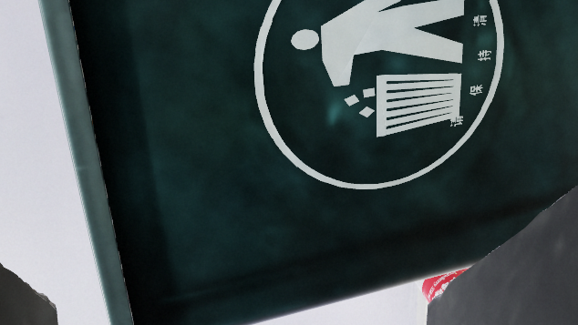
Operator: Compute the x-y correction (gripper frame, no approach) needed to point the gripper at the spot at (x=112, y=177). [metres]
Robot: 0.066 to the left, 0.020 down
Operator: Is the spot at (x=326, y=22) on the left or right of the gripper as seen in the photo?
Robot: right
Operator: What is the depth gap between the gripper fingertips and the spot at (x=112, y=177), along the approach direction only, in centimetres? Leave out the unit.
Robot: 15.3
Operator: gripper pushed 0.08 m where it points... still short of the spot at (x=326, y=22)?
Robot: Yes
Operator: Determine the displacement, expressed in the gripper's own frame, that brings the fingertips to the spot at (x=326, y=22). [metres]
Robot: 0.036 to the right, 0.052 up, 0.166 forward
